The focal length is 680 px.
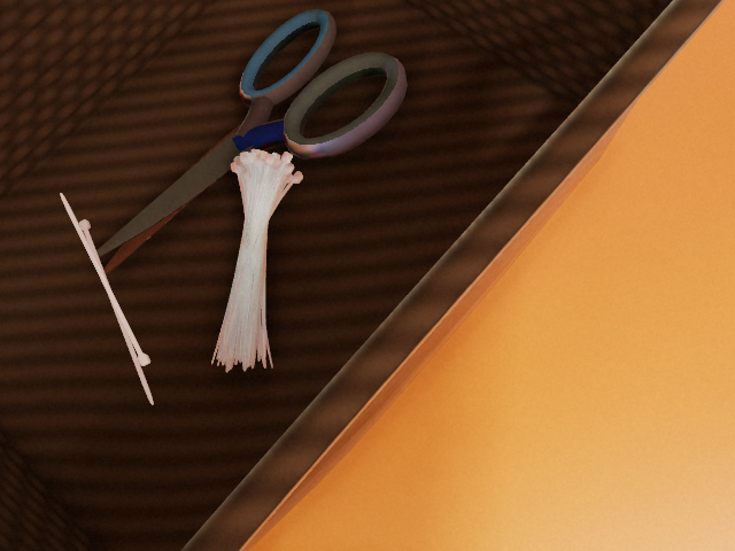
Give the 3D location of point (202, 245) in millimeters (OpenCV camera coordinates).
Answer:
(-81, -15, 333)

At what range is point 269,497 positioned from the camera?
0.527ft

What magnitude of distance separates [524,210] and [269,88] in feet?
0.67

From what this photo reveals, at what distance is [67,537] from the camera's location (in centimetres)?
27.7

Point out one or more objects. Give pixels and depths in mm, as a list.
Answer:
- scissors (373, 121): 325 mm
- white zip tie (145, 361): 308 mm

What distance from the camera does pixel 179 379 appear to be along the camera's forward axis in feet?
1.02

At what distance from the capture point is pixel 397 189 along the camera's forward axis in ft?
1.08

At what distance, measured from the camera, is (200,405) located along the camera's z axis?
0.30 metres

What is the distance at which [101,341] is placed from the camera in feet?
1.06

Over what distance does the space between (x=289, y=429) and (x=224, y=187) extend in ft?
0.67

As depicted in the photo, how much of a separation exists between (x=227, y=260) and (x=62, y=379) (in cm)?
9.5

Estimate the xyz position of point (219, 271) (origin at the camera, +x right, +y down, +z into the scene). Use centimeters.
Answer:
(-7.1, -0.2, 32.7)

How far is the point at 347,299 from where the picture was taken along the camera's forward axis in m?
0.31

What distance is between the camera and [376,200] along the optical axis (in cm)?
32.9

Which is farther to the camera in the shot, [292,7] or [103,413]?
[292,7]

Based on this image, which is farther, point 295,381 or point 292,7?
point 292,7

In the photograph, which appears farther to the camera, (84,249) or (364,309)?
(84,249)

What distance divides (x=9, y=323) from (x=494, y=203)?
26.3 cm
